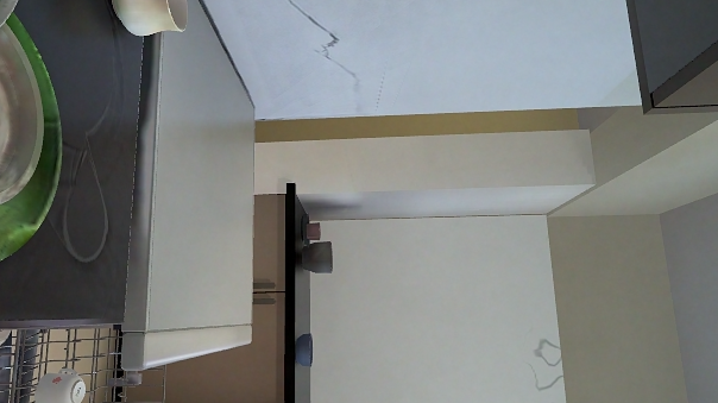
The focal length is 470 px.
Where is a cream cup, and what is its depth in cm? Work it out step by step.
Location: (140, 11)
Edge pixels: (112, 3), (186, 3)
Size in pixels = 186 − 112 = 74 px
True size ≈ 8.5 cm
Distance from the camera = focal length × true size / size in pixels = 470 × 8.5 / 74 = 54.0 cm
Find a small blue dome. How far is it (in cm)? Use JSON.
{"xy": [303, 352], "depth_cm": 196.2}
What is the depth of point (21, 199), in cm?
34.7
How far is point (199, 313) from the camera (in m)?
0.774
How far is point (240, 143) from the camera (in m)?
1.083
